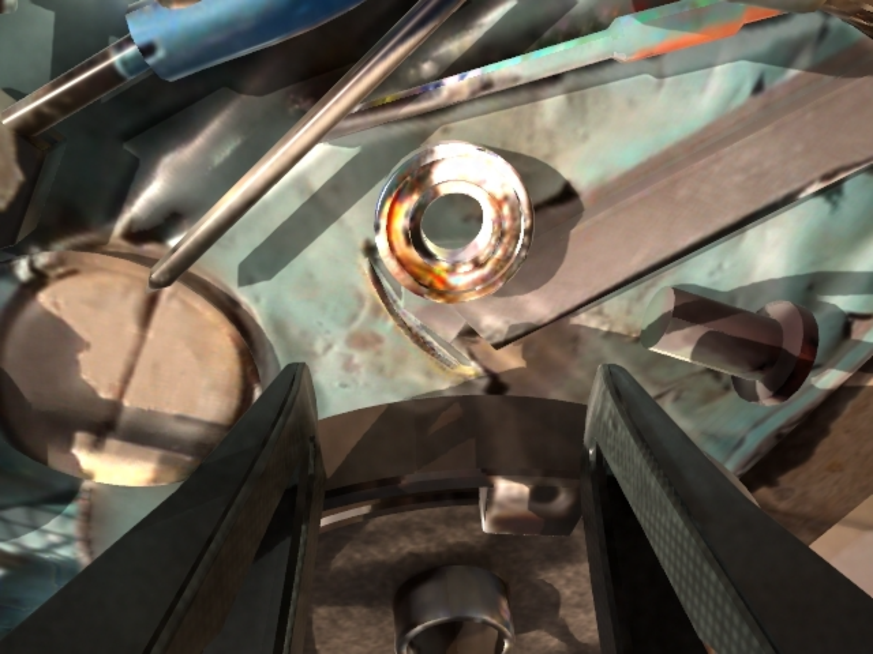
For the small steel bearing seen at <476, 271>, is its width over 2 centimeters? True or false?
True.

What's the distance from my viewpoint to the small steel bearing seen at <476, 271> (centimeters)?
12.8 centimeters.

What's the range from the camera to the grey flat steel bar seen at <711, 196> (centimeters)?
13.3 centimeters.

